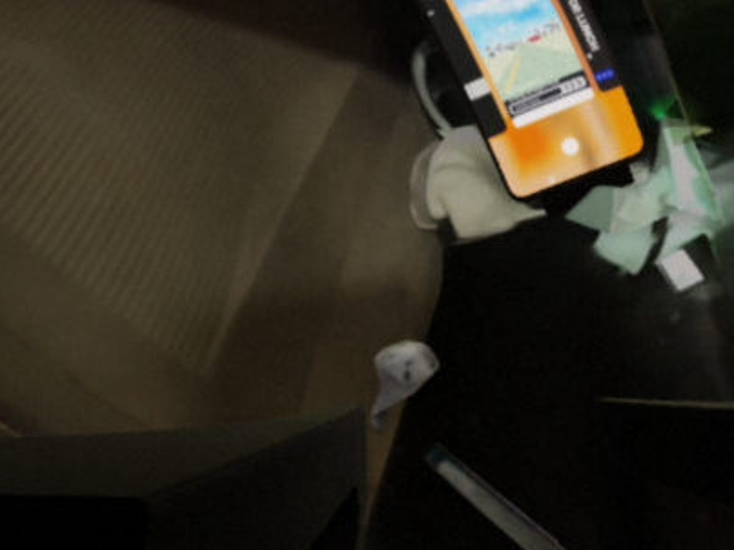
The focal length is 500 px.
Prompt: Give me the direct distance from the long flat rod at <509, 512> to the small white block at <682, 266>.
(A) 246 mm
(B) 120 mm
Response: B

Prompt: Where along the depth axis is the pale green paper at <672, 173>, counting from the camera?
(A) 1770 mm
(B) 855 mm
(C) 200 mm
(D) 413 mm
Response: C

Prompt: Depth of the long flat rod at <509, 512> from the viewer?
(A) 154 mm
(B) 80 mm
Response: A

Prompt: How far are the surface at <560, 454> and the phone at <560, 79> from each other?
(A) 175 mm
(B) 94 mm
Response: A

